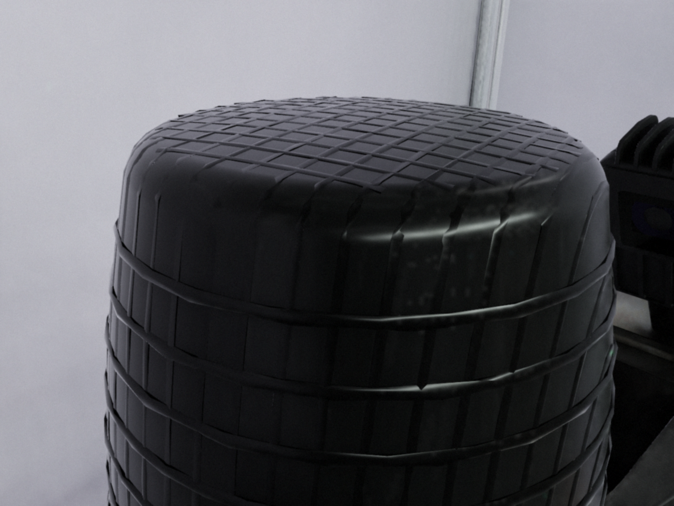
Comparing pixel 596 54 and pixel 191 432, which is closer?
pixel 191 432

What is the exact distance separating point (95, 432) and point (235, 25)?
0.280 metres

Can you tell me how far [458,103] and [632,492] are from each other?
49.6cm

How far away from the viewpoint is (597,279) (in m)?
0.043

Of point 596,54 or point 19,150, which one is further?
point 596,54

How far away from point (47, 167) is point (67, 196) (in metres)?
0.020

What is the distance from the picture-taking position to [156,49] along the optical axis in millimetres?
381

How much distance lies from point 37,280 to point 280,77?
8.12 inches

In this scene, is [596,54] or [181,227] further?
[596,54]

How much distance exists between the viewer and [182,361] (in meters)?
0.040

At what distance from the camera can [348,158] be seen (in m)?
0.041

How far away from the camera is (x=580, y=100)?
23.24 inches

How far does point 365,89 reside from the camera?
20.58 inches

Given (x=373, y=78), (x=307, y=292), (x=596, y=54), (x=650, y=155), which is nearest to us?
(x=307, y=292)

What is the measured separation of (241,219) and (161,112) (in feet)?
1.256

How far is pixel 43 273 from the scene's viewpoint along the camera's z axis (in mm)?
375

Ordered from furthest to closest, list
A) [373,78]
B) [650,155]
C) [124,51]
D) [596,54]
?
[596,54]
[373,78]
[124,51]
[650,155]

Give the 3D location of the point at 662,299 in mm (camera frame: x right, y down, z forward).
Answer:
(97, 14, 196)

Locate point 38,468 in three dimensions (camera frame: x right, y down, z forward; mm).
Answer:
(-187, 135, 411)

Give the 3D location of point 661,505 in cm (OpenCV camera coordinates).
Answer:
(8.3, 6.5, 16.9)

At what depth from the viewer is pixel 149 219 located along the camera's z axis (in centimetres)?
4.1

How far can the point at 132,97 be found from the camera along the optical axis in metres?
0.380

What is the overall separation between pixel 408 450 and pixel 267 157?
0.064 feet
